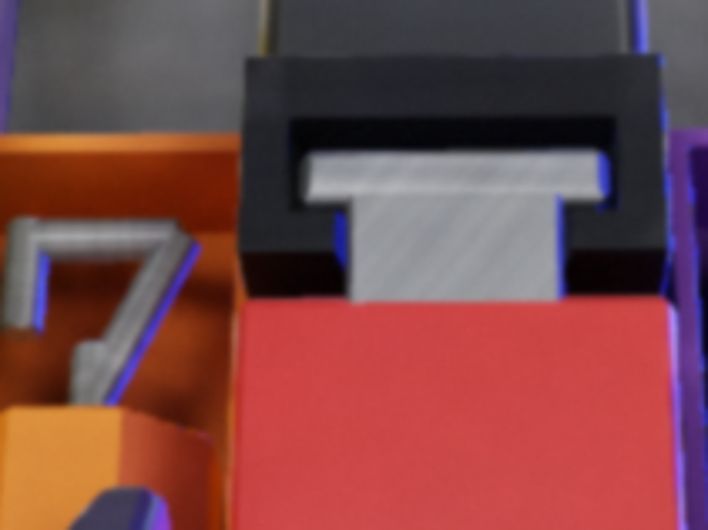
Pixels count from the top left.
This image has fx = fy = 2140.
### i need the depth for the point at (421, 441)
0.122 m

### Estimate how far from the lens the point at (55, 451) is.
0.132 m

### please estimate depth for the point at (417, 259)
0.127 m

